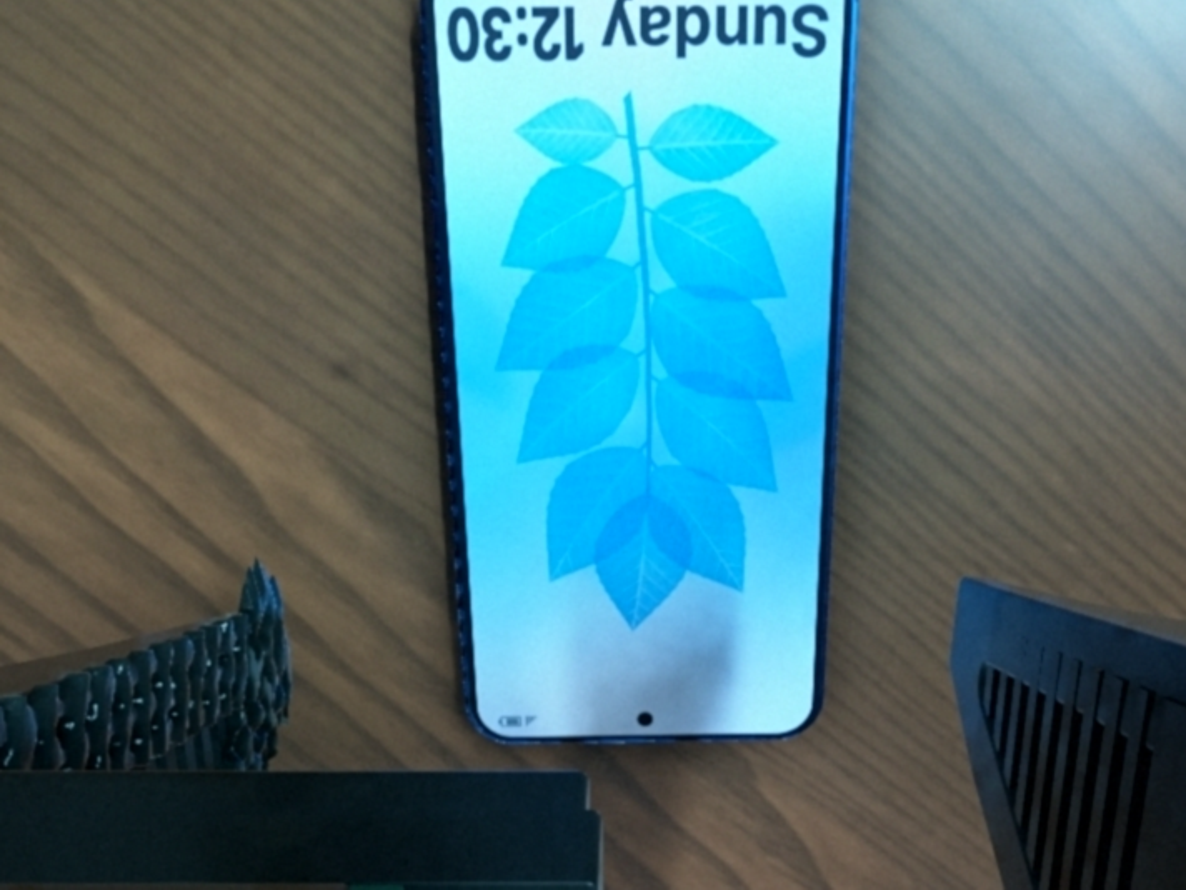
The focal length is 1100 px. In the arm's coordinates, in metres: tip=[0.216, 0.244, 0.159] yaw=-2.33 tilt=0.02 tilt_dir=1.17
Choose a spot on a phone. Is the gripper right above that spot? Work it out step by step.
Phone: pixel (607, 475)
Spot straight below the gripper: (626, 470)
Error right in the image ~ -0.004 m
Error up in the image ~ -0.001 m
Image right, in the arm's axes = (cos(yaw), sin(yaw)) = (cos(-2.33), sin(-2.33)) = (-0.688, -0.725)
Image up, in the arm's axes = (-sin(yaw), cos(yaw)) = (0.725, -0.688)
Move = error right * image right + error up * image up = -0.004 * (-0.688, -0.725) + (-0.001) * (0.725, -0.688) = (0.002, 0.004) m
New position = tip + move = (0.216, 0.244) + (0.002, 0.004) = (0.218, 0.248) m
Length of the move = sqrt(0.002**2 + 0.004**2) = 0.004 m
Lined up (within 0.02 m)? 0.004 < 0.02, so yes
